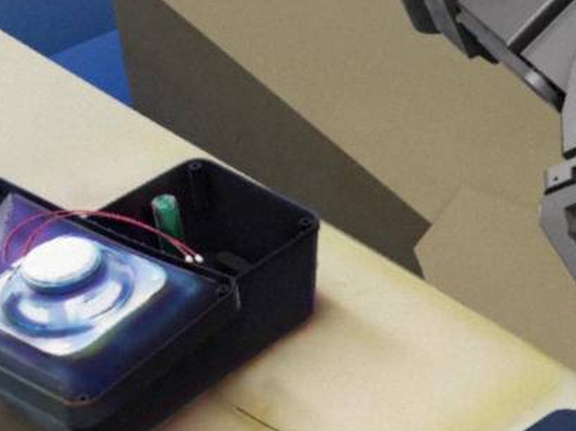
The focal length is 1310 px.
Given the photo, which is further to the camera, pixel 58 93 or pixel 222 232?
pixel 58 93

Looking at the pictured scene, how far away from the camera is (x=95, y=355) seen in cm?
79.4

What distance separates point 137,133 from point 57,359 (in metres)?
0.461

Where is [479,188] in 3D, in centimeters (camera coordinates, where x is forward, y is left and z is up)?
(169.6, -24.9, 3.5)

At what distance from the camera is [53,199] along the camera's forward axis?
114.1 cm

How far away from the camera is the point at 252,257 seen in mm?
1009

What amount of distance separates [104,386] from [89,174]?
0.411 m

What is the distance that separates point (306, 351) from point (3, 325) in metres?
0.228

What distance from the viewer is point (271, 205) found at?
0.969 m

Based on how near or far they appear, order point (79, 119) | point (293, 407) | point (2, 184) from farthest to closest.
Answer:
1. point (79, 119)
2. point (2, 184)
3. point (293, 407)

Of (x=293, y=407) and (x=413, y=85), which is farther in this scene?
(x=413, y=85)

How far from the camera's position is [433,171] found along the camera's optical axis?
1739mm

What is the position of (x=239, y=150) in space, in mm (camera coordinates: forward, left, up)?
(2176, 80, 108)

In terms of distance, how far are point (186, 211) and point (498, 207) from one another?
718 millimetres

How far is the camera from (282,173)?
2.039m

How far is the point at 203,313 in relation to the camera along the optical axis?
0.839 meters

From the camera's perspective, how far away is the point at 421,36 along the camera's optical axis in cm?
206.5

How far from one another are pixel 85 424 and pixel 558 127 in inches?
46.09

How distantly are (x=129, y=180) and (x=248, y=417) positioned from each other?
0.333 meters

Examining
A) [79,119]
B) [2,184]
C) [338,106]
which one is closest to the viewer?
[2,184]

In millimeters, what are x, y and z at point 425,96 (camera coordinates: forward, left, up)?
(1906, -201, 174)

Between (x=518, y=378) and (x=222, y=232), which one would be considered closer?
(x=518, y=378)

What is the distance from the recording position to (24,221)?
920 millimetres
